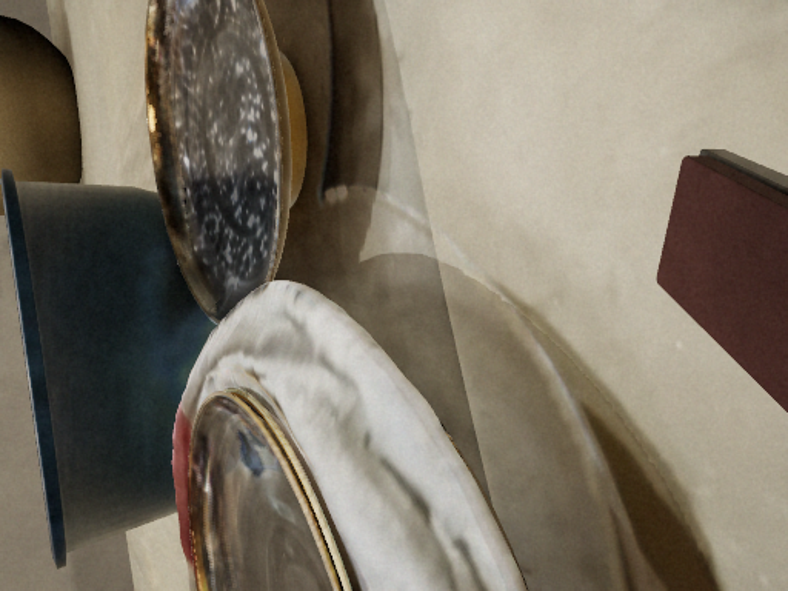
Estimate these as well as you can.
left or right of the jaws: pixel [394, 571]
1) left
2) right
2
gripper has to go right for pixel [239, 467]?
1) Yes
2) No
2
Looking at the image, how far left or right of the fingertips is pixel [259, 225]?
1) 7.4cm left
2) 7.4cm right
1
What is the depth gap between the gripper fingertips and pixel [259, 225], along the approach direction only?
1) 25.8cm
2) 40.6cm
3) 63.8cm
2
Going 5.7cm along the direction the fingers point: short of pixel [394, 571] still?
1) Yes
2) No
1
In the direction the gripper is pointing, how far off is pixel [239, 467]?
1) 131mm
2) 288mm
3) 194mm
2
